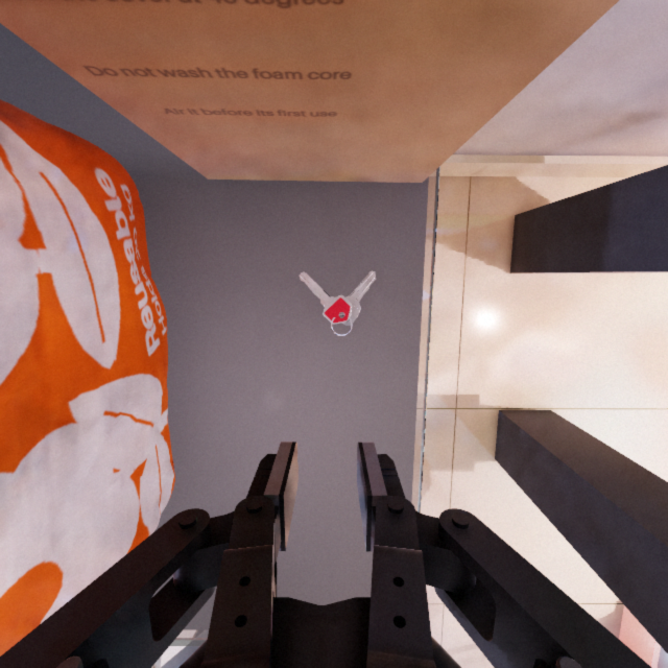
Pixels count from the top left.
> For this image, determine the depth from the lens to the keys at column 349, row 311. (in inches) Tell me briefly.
The keys at column 349, row 311 sit about 11.5 inches away.
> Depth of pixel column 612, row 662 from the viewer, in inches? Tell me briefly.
It's roughly 2.7 inches from the lens.
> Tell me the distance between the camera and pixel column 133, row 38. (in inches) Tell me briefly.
4.1 inches or so.
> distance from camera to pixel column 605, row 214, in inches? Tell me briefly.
It's roughly 23.0 inches from the lens.
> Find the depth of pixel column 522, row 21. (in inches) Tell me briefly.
Looks like 3.9 inches.
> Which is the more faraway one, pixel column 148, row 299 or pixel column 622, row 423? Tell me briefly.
Pixel column 622, row 423, by depth.
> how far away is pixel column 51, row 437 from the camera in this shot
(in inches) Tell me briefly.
I'd estimate 6.8 inches.
